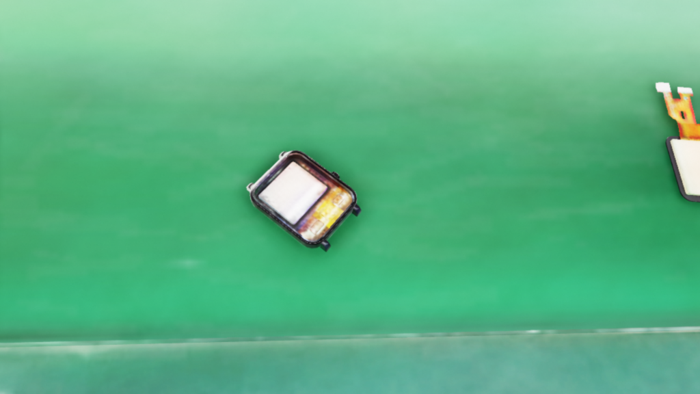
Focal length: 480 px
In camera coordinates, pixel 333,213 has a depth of 23.6 centimetres.
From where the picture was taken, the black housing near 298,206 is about 23.6 centimetres away.
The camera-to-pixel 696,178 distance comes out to 26.7 centimetres.
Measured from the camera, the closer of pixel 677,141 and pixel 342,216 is pixel 342,216.
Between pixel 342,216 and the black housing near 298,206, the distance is 2.3 centimetres.
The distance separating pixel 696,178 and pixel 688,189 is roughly 1.0 centimetres.
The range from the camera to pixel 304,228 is 23.3 centimetres.
